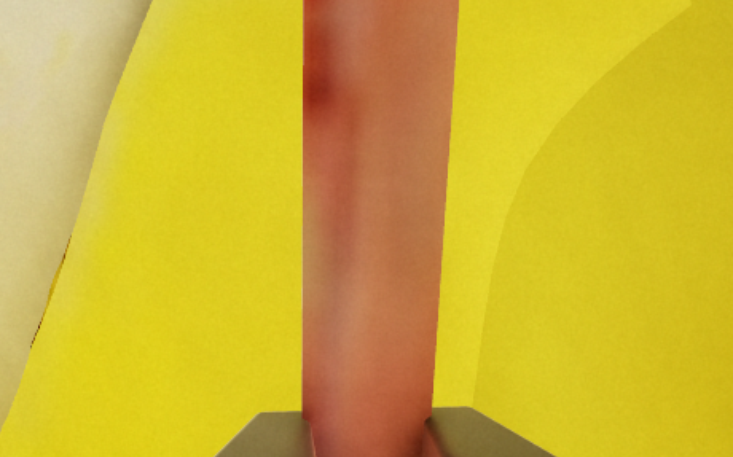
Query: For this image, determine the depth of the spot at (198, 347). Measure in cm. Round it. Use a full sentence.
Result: The spot at (198, 347) lies at roughly 21 cm from the camera.
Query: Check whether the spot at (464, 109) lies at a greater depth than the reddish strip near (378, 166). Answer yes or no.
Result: Yes
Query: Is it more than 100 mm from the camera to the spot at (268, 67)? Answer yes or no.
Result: Yes
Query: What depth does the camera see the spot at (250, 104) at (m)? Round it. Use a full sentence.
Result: The spot at (250, 104) sits 0.21 m from the camera.
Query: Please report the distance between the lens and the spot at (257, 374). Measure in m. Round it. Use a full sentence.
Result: The spot at (257, 374) appears at a camera distance of 0.20 m.
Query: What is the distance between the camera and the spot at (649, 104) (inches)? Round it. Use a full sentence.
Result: The spot at (649, 104) sits 8 in from the camera.
